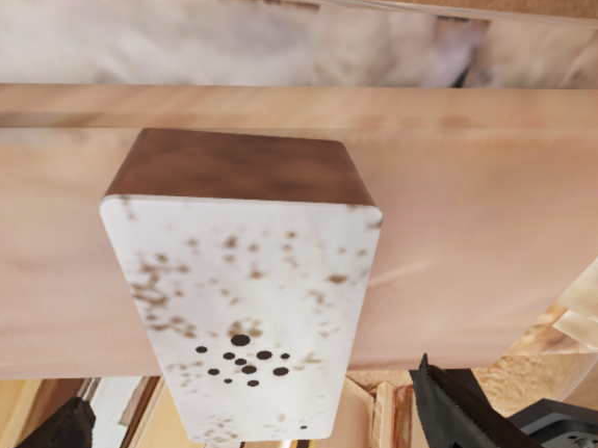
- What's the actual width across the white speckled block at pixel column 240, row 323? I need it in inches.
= 2.4
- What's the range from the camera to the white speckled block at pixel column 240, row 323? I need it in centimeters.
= 9.7
